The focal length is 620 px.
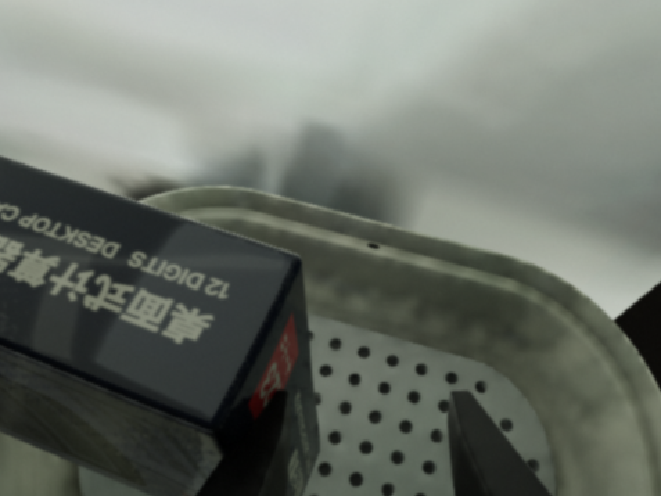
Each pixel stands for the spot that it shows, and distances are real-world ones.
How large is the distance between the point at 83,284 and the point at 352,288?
22.9 centimetres

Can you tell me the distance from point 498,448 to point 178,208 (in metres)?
0.252

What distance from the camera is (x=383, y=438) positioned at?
301 millimetres

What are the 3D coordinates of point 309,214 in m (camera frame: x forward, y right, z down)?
(0.324, -0.011, -0.017)

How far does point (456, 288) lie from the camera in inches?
12.45

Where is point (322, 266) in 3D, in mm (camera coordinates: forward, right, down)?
(338, -4, 10)

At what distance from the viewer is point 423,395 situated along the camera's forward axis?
1.023 feet

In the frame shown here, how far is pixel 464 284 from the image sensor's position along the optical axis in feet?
1.025

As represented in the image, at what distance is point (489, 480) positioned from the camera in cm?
10.8

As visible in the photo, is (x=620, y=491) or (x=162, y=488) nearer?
(x=162, y=488)

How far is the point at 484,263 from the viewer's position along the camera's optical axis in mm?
308

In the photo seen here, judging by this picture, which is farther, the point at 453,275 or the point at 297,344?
the point at 453,275

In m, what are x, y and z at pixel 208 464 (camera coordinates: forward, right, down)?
(0.133, -0.026, 0.046)

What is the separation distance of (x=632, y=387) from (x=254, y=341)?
224 millimetres

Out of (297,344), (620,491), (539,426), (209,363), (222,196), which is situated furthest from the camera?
(222,196)

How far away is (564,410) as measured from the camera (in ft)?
1.004

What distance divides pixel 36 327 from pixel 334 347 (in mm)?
228

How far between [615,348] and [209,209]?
0.700ft

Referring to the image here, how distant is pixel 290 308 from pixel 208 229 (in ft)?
0.075

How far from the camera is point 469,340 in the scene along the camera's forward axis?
1.084 ft

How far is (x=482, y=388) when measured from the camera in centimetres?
31.7

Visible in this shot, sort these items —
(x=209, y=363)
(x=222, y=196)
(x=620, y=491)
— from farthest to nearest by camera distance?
1. (x=222, y=196)
2. (x=620, y=491)
3. (x=209, y=363)

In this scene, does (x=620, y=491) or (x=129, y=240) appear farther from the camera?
(x=620, y=491)
